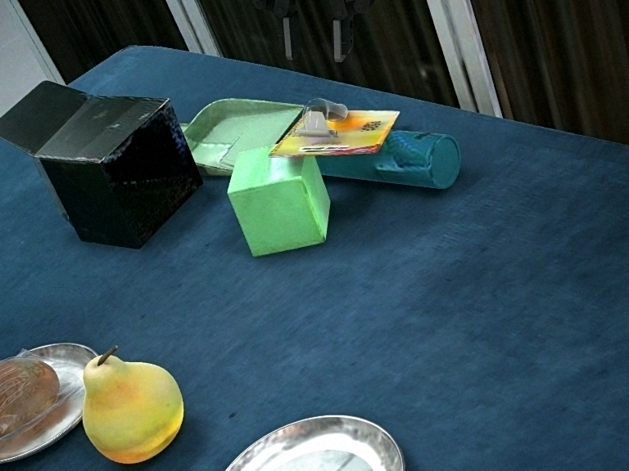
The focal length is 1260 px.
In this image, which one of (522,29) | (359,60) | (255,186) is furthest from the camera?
(359,60)

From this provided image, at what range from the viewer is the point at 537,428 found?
83.0 centimetres

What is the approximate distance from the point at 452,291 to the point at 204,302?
22.6 centimetres

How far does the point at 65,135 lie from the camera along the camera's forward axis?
120.3 centimetres

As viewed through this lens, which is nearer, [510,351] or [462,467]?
[462,467]

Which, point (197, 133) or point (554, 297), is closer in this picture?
point (554, 297)

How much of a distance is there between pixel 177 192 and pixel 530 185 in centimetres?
35.3

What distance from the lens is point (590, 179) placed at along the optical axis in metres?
1.04

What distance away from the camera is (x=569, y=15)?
3.991 feet

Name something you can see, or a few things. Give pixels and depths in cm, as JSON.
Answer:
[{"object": "yellow carded package", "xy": [314, 129], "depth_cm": 107.8}, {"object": "light green cube block", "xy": [262, 200], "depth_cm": 107.6}, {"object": "yellow pear", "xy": [122, 432], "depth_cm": 90.1}, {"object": "black box", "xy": [140, 168], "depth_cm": 117.8}]

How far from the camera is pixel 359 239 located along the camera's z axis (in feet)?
3.54

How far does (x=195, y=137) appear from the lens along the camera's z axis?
1.32 metres

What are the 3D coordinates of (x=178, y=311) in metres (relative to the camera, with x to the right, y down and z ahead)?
(-0.116, 0.065, 1.082)

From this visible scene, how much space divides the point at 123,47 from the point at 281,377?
1034 mm

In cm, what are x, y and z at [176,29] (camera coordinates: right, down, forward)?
(-18.7, -28.1, 171.4)

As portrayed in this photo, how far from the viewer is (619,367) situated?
33.50 inches

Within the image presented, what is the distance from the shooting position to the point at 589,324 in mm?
896

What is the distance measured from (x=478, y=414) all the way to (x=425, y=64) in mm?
579
